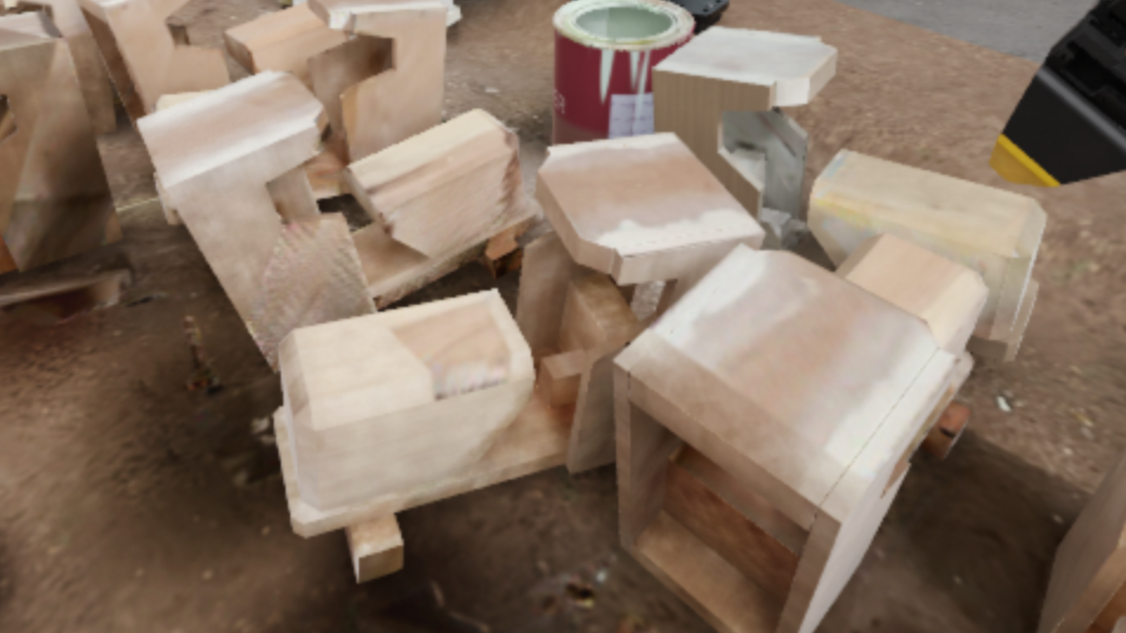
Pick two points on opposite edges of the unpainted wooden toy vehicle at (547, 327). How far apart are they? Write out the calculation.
Actual size ≈ 28.1 cm
Edges: (290, 512), (732, 196)
Size in the image = √((732 - 290)² + (512 - 196)²) = 543 px
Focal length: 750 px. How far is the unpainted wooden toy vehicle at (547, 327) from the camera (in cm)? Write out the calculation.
Distance from the camera = focal length × actual size / size in the image = 750 × 28.1 / 543 = 38.8 cm
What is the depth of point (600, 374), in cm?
39.0
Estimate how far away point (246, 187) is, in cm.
44.2
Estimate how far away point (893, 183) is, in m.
0.496
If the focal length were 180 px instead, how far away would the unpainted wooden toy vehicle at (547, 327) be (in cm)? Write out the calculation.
Distance from the camera = focal length × actual size / size in the image = 180 × 28.1 / 543 = 9.3 cm
